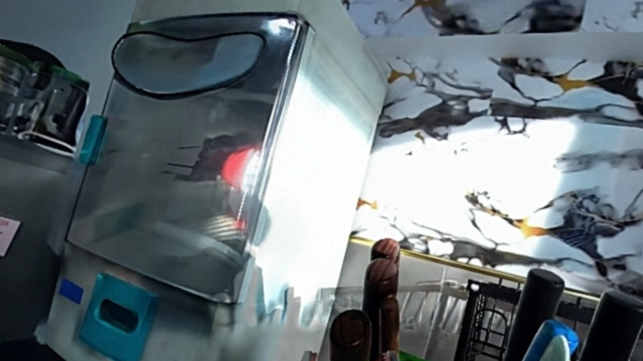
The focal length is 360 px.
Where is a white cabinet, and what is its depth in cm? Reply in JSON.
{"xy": [162, 225], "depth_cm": 51.2}
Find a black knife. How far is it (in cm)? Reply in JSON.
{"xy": [603, 346], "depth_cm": 21.9}
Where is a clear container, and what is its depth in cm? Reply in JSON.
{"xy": [52, 92], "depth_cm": 62.9}
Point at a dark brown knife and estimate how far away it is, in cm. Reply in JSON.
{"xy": [357, 353], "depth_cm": 18.5}
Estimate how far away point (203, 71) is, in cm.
51.4
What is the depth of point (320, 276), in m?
0.69
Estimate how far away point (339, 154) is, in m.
0.66
